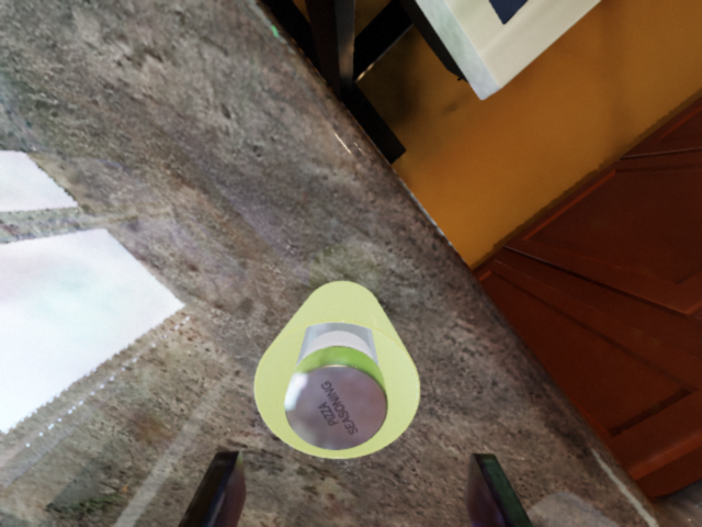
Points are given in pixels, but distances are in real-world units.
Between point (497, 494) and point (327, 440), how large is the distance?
0.230 feet

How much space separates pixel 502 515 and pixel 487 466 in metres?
0.012

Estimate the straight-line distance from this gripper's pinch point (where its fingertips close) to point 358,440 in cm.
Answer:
2.7

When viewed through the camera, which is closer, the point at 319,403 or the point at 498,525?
the point at 498,525

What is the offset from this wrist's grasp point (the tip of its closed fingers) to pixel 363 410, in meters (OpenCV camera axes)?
(0.004, -0.003, 0.020)

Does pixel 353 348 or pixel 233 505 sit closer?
pixel 233 505

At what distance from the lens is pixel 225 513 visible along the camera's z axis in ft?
0.241

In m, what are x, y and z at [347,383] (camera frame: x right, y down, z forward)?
(-0.002, 0.050, 0.112)

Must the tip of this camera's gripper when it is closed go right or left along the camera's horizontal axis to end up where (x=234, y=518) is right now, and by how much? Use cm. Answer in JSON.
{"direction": "left", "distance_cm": 3.6}

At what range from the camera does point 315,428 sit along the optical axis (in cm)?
11.7

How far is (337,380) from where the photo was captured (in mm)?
112

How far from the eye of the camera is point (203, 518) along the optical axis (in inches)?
2.65

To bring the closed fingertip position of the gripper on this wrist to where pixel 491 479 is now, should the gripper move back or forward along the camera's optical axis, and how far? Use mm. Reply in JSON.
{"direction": "back", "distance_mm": 20}

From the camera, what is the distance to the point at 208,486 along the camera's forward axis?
0.244 feet

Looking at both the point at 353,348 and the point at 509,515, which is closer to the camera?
the point at 509,515

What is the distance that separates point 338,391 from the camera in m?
0.113

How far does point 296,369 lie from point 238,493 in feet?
0.148

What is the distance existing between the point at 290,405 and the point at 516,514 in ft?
0.267

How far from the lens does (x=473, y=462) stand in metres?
0.083

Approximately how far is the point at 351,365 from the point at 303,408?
2.9cm

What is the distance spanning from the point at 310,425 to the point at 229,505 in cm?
4.4

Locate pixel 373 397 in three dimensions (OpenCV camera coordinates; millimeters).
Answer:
(9, 57, 114)

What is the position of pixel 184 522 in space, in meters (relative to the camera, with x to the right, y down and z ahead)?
(-0.041, 0.064, 0.067)

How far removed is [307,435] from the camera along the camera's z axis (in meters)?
0.118

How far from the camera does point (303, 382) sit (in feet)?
0.366
